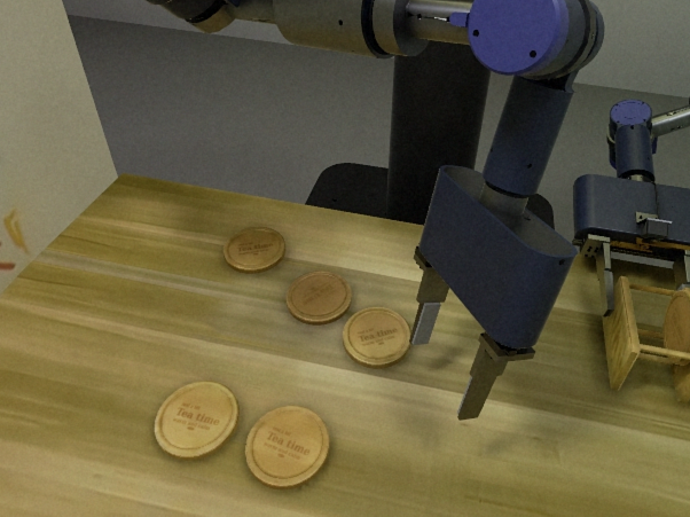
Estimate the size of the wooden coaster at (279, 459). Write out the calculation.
Actual span ≈ 7.6 cm
Edges: (245, 447), (330, 447)
Span in the image = 330 - 245 = 85 px
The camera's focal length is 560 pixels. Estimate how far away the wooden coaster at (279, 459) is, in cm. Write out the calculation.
Depth = focal length × actual span / span in the image = 560 × 7.6 / 85 = 50.1 cm
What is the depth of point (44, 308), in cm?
62.9
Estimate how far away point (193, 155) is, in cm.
209.5
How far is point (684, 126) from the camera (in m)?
0.830
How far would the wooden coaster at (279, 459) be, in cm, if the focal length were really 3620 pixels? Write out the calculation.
Depth = focal length × actual span / span in the image = 3620 × 7.6 / 85 = 323.7 cm
